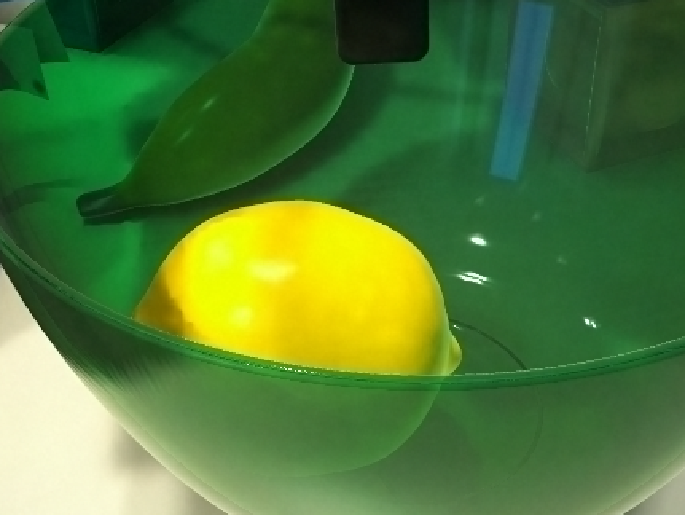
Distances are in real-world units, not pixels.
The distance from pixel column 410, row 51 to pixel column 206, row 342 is 98 millimetres.
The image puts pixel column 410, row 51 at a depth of 235 millimetres.
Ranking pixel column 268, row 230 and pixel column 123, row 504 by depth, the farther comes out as pixel column 123, row 504.
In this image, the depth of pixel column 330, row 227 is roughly 181 millimetres.
